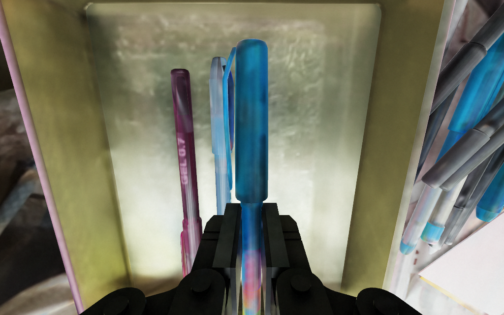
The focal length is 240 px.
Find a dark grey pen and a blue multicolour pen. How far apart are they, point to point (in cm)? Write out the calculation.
Dark grey pen: pixel (469, 62), depth ≈ 11.7 cm
Blue multicolour pen: pixel (245, 154), depth ≈ 8.4 cm
Offset across the image ≈ 11.9 cm
Depth offset = 11.7 − 8.4 = 3.3 cm
Total distance = √(offset across the image² + depth offset²) = √(11.9² + 3.3²) = 12.3 cm
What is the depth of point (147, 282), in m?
0.179
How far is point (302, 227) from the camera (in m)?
0.162
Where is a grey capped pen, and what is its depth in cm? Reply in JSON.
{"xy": [466, 141], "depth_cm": 13.0}
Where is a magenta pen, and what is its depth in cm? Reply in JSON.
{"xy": [185, 154], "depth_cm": 13.6}
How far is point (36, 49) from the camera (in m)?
0.099
